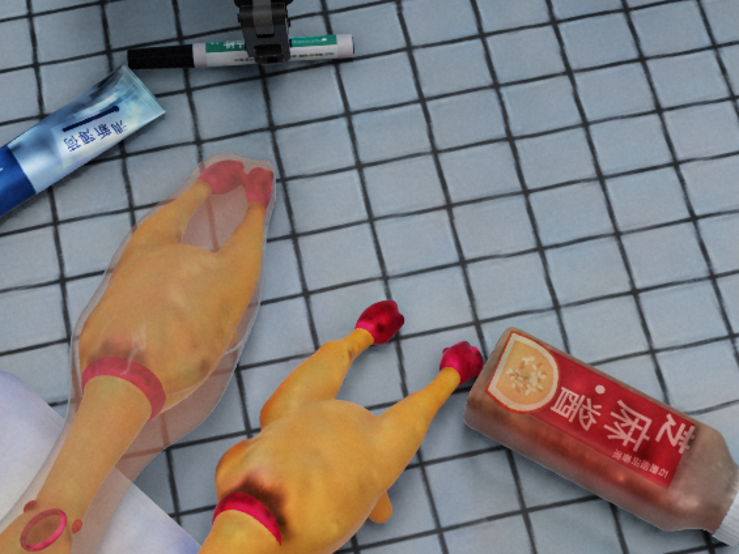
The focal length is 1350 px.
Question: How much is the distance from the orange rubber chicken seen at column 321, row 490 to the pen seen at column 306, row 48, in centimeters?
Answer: It's about 31.5 cm.

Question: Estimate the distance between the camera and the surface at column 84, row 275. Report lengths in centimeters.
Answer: The depth is 80.1 cm.

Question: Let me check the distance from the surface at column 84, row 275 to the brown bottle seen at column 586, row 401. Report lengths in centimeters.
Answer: About 30.5 cm apart.

